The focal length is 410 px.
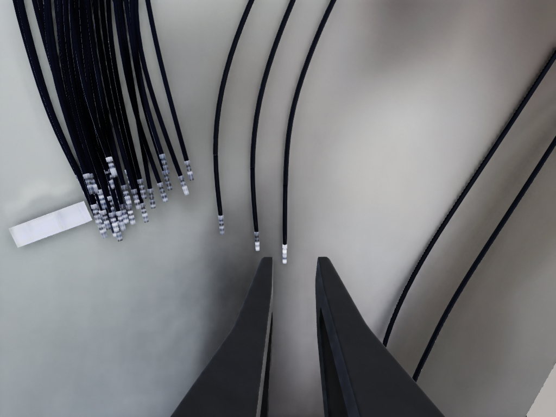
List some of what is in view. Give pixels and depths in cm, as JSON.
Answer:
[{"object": "black wire", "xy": [284, 214], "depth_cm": 15.6}, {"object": "white connector housing", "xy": [21, 232], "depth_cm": 15.3}]

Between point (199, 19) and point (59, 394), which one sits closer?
point (199, 19)

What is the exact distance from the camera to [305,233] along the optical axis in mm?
160

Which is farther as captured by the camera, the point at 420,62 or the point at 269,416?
the point at 269,416

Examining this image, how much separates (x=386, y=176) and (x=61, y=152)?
12.2 cm

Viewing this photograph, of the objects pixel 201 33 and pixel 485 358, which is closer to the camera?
pixel 201 33

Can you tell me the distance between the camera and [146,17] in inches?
5.75

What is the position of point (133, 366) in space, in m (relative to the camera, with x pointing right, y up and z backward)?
(-0.059, -0.065, -0.169)

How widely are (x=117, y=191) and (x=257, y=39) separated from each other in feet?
0.249

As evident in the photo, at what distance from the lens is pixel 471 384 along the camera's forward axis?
17.0cm

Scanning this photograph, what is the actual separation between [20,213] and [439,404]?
0.185 meters

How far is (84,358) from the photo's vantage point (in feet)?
0.553

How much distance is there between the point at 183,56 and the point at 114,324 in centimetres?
10.8

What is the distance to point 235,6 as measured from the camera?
0.477 feet

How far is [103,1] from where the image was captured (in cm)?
14.3

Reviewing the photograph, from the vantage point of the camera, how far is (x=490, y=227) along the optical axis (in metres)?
0.159

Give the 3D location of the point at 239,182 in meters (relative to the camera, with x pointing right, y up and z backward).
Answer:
(-0.015, 0.010, -0.156)

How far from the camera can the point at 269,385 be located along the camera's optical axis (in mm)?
115
